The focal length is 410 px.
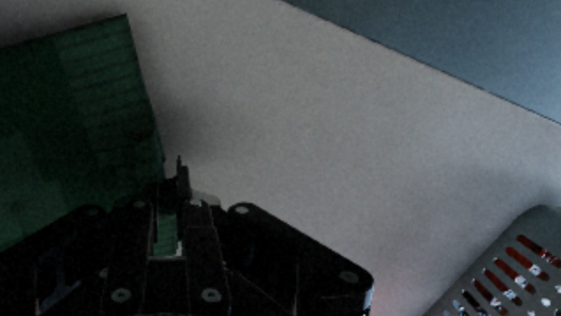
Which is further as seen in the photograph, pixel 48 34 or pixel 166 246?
pixel 166 246

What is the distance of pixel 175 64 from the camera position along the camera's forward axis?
0.642 ft

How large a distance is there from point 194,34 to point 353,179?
0.190 m

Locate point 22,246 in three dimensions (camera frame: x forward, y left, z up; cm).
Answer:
(13.0, 8.9, -3.2)

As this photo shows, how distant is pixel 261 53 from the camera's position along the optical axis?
221 millimetres

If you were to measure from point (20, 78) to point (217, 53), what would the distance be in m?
0.097

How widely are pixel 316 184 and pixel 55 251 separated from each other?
21.2 centimetres

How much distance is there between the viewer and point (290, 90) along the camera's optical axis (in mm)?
249

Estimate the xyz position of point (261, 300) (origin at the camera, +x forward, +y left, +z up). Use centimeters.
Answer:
(13.2, 0.8, -4.2)

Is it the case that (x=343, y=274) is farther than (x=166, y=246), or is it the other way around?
(x=166, y=246)

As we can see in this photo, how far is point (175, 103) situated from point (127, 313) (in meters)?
0.124

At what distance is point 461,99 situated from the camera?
345mm

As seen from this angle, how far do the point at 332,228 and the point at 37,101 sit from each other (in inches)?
10.57

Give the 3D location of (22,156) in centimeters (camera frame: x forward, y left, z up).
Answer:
(16.9, 12.0, -0.1)

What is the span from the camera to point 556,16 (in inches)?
70.36

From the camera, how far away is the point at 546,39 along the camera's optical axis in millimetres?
1851

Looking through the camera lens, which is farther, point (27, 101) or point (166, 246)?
point (166, 246)

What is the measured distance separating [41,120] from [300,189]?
0.642 ft

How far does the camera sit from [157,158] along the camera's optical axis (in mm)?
190

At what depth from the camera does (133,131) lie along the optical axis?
0.618 ft

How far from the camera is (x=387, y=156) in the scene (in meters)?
0.344
